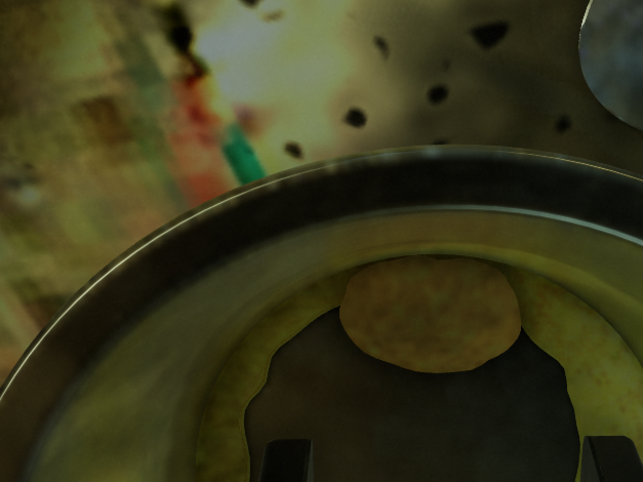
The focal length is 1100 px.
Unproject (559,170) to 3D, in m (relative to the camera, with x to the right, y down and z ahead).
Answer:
(0.029, -0.009, 0.132)

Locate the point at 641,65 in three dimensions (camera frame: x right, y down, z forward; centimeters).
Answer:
(4.7, -2.6, 16.0)

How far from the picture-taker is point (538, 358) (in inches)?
7.53

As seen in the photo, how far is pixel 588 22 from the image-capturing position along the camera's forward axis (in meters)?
0.152

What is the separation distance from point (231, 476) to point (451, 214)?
8.3 cm

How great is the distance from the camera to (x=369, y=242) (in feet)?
0.531

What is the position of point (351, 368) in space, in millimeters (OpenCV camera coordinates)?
(5, 23, 194)

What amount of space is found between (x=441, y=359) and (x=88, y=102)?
7.3 cm

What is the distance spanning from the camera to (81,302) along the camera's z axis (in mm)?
140

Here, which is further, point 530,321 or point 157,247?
point 530,321

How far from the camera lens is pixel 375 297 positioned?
7.21 inches

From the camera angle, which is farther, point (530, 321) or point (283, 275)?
point (530, 321)

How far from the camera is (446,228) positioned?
15.3 cm

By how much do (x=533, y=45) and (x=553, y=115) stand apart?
0.012m

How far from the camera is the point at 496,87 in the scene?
0.179 metres

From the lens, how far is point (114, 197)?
18.8 centimetres

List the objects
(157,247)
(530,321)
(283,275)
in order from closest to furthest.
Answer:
(157,247) → (283,275) → (530,321)

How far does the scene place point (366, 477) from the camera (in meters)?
0.200

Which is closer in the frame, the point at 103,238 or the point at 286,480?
the point at 286,480

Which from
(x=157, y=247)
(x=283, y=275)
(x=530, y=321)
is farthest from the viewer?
(x=530, y=321)

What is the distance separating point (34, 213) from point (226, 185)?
0.033 m

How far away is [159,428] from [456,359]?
5.1 cm

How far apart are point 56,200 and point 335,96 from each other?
0.051 m
